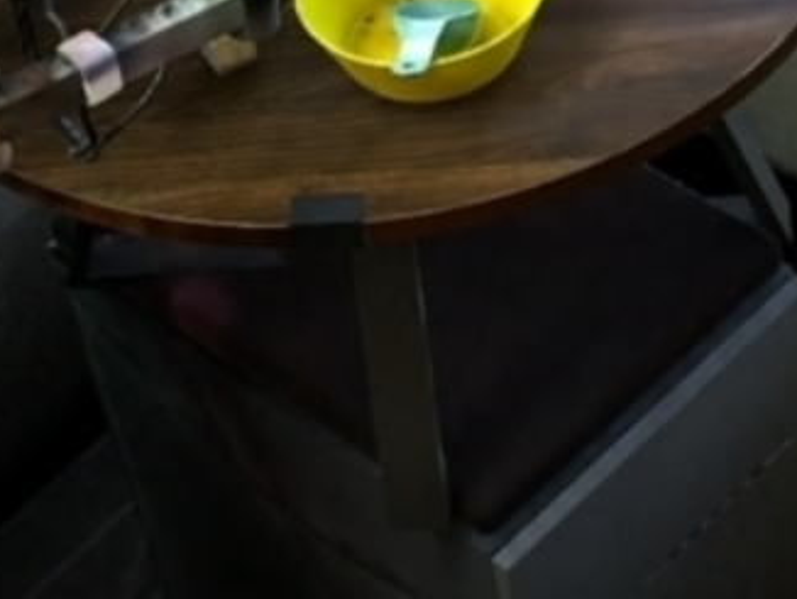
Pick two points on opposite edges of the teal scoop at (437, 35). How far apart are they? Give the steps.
Real size: about 5.4 cm
Endpoints: (396, 35), (476, 35)
Size in pixels = 476 - 396 = 80 px
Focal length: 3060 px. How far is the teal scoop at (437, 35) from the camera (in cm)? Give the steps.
Distance = focal length * real size / size in pixels = 3060 * 5.4 / 80 = 206.6 cm
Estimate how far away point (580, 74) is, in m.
2.112
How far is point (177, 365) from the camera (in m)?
2.608
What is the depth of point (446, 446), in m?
2.416
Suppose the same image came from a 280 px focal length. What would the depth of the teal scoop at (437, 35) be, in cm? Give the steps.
Distance = focal length * real size / size in pixels = 280 * 5.4 / 80 = 18.9 cm
